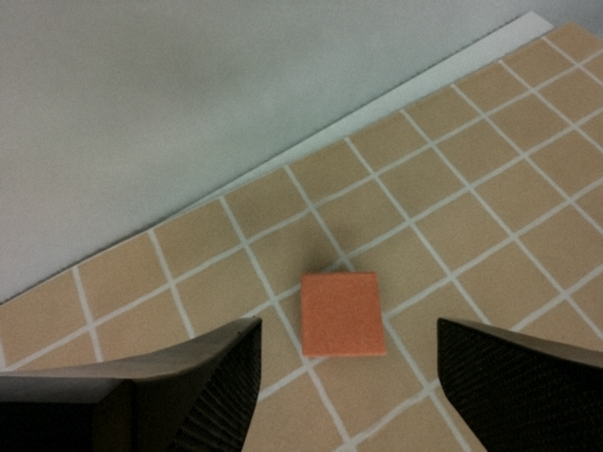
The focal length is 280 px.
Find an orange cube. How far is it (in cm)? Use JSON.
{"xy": [330, 308], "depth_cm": 12.0}
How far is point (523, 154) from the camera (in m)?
0.18
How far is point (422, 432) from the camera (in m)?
0.13
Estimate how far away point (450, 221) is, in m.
0.17
